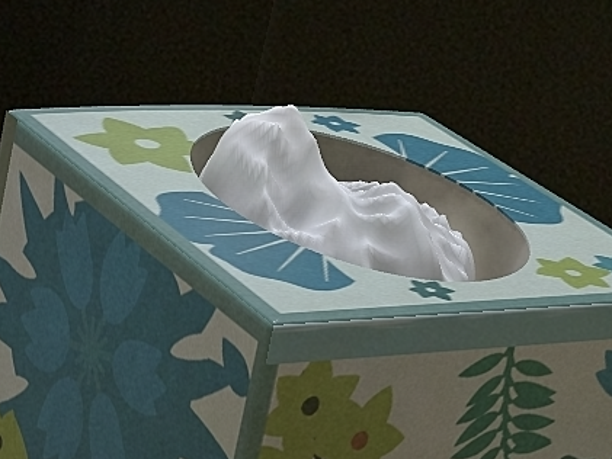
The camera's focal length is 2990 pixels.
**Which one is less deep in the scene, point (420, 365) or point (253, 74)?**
Point (420, 365) is closest.

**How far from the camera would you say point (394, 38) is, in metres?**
Depth: 2.55 m.

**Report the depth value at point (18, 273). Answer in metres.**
The depth is 0.63 m.

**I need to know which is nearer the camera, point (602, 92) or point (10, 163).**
I'd say point (10, 163).

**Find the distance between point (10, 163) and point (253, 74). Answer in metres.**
~2.03 m

